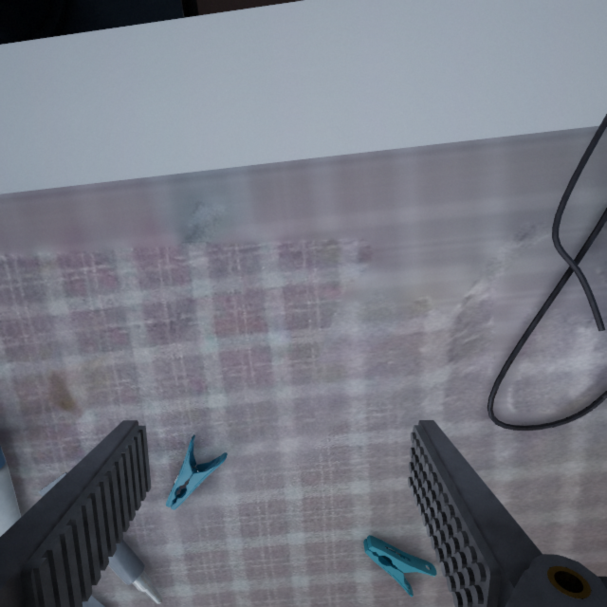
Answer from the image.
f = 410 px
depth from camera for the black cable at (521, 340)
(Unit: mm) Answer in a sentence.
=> In camera coordinates, the black cable at (521, 340) has a depth of 261 millimetres.
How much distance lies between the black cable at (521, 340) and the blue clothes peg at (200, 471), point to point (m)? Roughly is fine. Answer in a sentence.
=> The estimated distance from the blue clothes peg at (200, 471) to the black cable at (521, 340) is 0.23 metres.
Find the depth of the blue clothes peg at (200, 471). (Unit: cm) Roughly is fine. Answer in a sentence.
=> In this image, the depth of the blue clothes peg at (200, 471) is roughly 28 centimetres.
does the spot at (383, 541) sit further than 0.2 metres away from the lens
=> yep
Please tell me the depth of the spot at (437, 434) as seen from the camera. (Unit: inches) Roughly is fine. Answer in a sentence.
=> The camera sees the spot at (437, 434) at a depth of 5 inches.
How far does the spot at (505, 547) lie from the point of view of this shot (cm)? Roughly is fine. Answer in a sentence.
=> Relative to the camera, the spot at (505, 547) sits at a depth of 8 centimetres.
